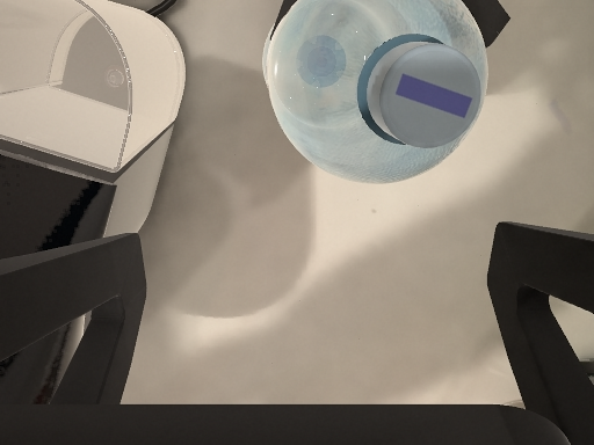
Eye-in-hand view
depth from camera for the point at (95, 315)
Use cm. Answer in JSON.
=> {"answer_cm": 10.0}
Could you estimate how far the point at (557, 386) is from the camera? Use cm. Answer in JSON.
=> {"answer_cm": 8.8}
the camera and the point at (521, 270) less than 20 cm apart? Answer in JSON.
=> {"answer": true}
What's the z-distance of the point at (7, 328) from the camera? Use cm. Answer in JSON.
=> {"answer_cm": 6.3}
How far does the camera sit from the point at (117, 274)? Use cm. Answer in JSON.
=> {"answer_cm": 9.7}
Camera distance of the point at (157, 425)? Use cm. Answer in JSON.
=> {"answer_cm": 3.1}
